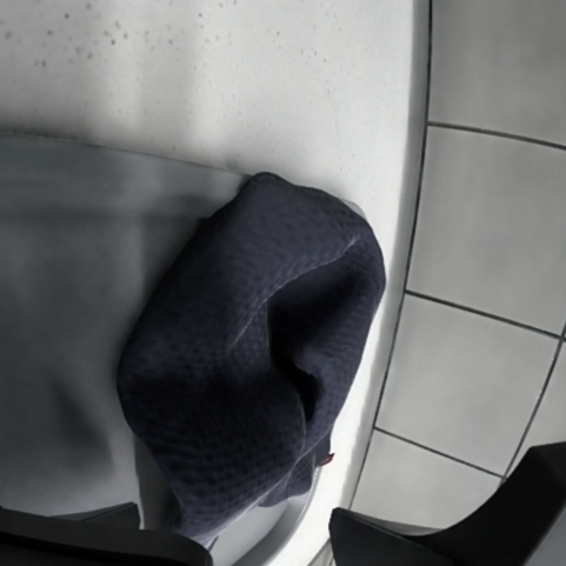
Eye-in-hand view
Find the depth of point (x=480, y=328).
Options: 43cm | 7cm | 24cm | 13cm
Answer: 43cm
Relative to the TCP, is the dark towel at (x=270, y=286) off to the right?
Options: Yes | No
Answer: Yes
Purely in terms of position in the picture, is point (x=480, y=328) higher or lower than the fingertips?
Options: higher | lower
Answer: higher
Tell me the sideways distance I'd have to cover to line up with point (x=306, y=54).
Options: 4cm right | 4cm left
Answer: 4cm right
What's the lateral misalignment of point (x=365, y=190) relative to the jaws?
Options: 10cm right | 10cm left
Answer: 10cm right
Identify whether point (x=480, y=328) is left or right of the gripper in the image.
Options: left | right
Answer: right
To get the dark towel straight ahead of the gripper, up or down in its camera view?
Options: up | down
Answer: up
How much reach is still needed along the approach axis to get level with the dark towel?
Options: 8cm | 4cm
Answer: 4cm
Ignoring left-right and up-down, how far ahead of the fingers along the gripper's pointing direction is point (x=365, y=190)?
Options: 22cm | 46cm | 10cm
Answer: 22cm
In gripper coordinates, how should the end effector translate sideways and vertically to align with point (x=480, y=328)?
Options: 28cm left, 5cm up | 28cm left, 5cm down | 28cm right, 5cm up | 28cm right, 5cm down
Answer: 28cm right, 5cm down
